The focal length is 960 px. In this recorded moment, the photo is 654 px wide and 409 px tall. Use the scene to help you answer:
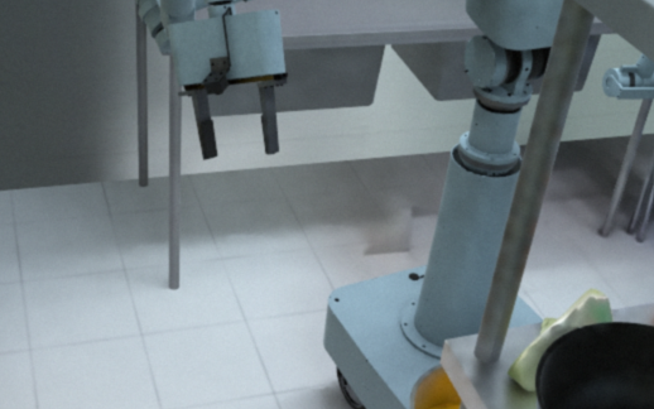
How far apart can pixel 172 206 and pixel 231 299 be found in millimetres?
366

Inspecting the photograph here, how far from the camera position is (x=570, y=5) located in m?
0.699

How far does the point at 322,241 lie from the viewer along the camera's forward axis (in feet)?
10.683

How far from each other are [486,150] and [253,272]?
1218 mm

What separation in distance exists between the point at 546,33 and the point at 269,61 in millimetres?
794

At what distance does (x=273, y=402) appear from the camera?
8.589 feet

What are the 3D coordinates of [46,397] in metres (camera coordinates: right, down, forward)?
(-0.750, 0.514, 2.554)

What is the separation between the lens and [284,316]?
2918 millimetres

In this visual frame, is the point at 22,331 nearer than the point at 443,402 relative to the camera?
No

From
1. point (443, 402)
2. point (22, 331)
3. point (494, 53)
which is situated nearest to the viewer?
point (443, 402)

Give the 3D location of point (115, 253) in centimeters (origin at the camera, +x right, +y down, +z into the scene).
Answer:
(-68.4, 15.7, 309.6)

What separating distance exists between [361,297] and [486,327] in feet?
5.279

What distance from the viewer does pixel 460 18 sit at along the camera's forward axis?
110.39 inches

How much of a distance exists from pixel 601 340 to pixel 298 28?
6.263 ft

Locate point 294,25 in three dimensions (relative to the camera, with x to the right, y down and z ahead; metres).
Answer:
(-0.089, -0.493, 2.644)

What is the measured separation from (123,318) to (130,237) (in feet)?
1.328

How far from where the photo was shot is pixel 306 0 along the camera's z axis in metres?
2.801

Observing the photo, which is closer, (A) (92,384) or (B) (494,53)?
(B) (494,53)

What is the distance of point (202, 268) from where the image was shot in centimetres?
307.4

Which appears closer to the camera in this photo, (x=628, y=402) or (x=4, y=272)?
(x=628, y=402)

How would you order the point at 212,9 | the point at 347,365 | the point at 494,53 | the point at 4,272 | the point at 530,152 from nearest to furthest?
1. the point at 530,152
2. the point at 212,9
3. the point at 494,53
4. the point at 347,365
5. the point at 4,272

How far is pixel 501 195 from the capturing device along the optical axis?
2.098 m

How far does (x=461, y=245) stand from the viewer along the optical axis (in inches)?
85.58
